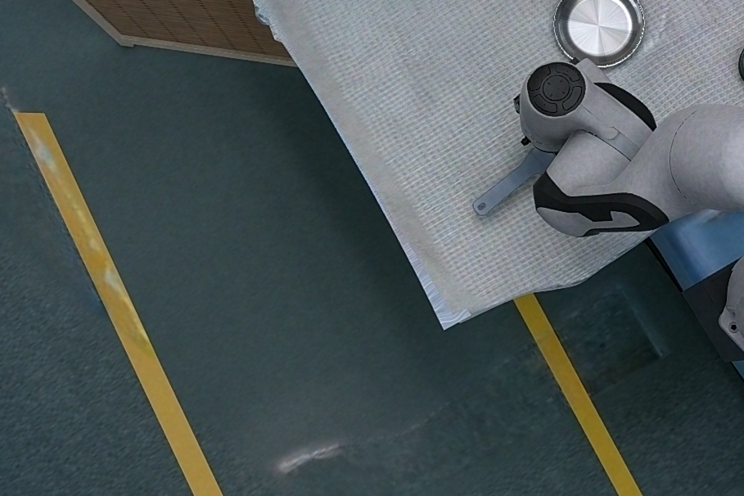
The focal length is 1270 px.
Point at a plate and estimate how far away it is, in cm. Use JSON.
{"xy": [602, 24], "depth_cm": 193.6}
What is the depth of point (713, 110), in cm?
128.9
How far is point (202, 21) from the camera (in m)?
2.492
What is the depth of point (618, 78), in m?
1.927
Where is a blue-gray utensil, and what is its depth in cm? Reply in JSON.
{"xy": [508, 182], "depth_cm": 188.6}
